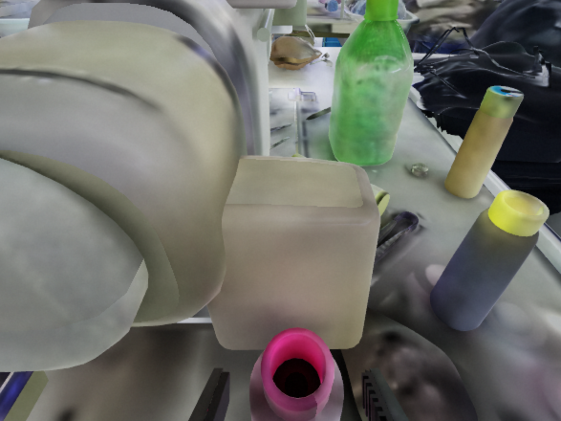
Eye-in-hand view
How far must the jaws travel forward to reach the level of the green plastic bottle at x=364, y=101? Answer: Roughly 20.3 cm
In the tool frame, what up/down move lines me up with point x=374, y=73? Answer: 20.3 cm up
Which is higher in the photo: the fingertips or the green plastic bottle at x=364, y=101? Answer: The green plastic bottle at x=364, y=101
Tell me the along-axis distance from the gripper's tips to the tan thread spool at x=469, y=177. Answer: Roughly 20.3 cm
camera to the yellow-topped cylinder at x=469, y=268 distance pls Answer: Roughly 18.9 cm
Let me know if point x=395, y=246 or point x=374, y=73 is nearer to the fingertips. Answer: Point x=395, y=246
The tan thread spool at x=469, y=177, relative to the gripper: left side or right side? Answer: Right
